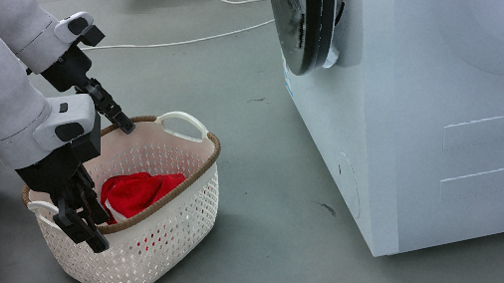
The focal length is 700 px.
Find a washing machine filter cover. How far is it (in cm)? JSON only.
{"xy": [346, 174], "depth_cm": 111.7}
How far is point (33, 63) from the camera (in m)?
1.117
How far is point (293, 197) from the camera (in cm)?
125.5
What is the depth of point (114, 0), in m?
2.220
